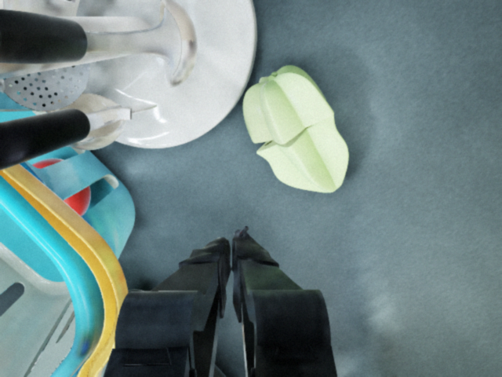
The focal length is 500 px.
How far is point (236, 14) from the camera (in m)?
0.286
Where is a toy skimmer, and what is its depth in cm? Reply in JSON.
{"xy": [52, 88], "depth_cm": 27.9}
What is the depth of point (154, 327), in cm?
12.9
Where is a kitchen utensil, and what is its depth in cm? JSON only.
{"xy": [33, 144], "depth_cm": 15.8}
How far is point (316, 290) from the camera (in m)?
0.137
